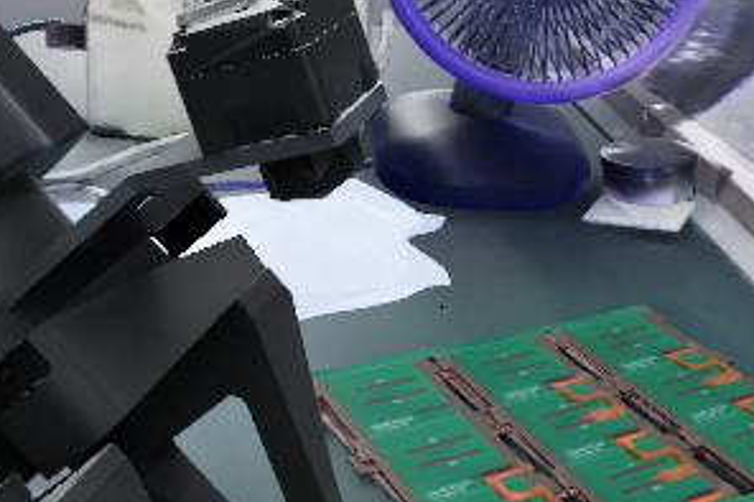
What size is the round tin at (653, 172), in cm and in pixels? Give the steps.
Actual size ≈ 4.1 cm
Endpoints: (604, 172), (695, 172)
Size in the image = 695 − 604 = 91 px
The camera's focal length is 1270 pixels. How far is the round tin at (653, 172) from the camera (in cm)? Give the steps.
Depth = focal length × actual size ÷ size in the image = 1270 × 4.1 ÷ 91 = 57.2 cm
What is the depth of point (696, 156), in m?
0.58
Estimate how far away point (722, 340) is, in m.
0.48
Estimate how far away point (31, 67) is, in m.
0.27
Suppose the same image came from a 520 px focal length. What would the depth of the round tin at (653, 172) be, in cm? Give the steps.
Depth = focal length × actual size ÷ size in the image = 520 × 4.1 ÷ 91 = 23.4 cm
